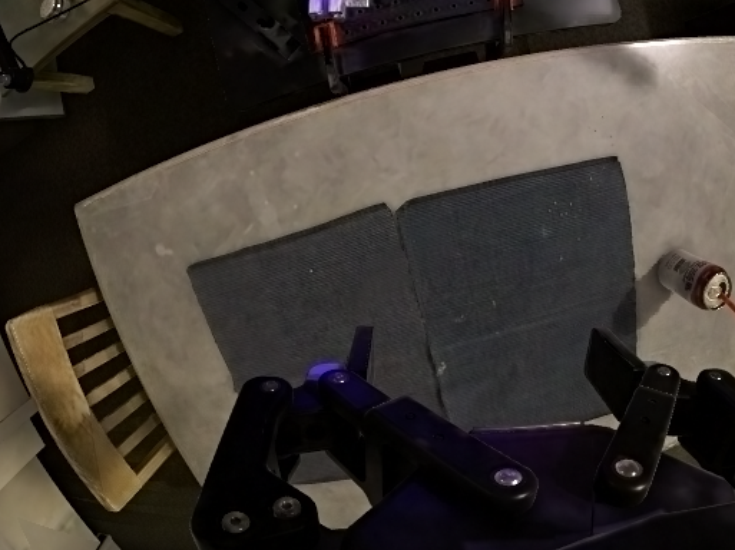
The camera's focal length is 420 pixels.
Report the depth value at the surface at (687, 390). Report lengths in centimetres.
~10.1cm

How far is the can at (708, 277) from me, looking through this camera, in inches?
~16.5in

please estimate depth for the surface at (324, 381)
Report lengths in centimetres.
~11.1cm

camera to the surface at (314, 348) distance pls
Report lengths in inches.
~24.7in

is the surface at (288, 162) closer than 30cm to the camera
no

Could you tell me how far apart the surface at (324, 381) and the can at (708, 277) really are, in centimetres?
~55.0cm

